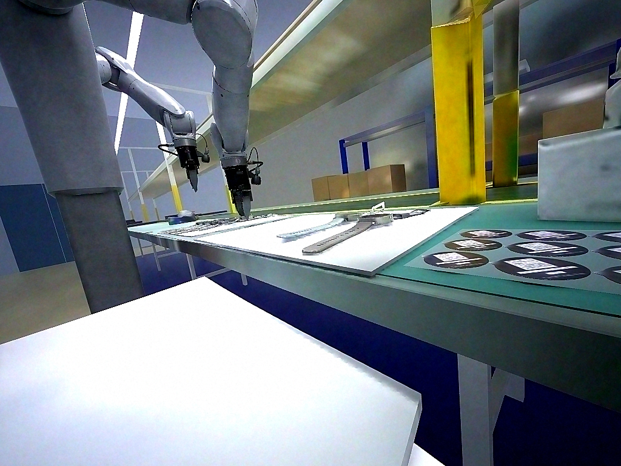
| the spot at 65,426 / the black round sticker at 561,270 distance | 28.5 centimetres |
| the watch at 324,246 distance to camera | 22.3 centimetres |
| distant one of the spot at 117,217, the black round sticker at 561,270 | the spot at 117,217 |
| additional distance the spot at 84,124 beyond the spot at 65,426 | 33.3 centimetres |
